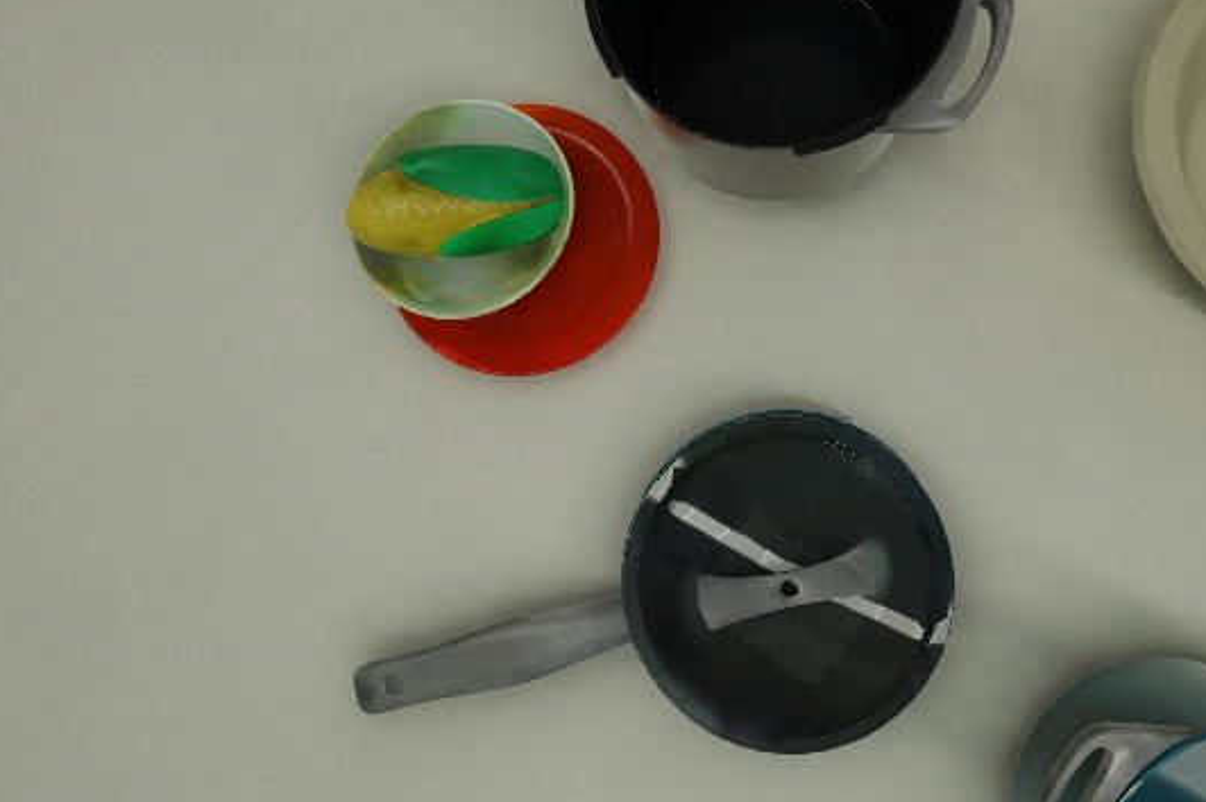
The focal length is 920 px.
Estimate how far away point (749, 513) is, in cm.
30.7
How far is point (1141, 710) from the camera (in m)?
0.283
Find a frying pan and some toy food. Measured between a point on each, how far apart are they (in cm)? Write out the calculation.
Frying pan: pixel (601, 630), depth ≈ 31.7 cm
Toy food: pixel (495, 211), depth ≈ 31.4 cm
Difference across the image ≈ 14.9 cm
Depth difference = 31.7 - 31.4 = 0.3 cm
Straight-line distance = sqrt(difference across the image^2 + depth difference^2) = sqrt(14.9^2 + 0.3^2) = 14.9 cm
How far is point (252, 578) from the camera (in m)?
0.349
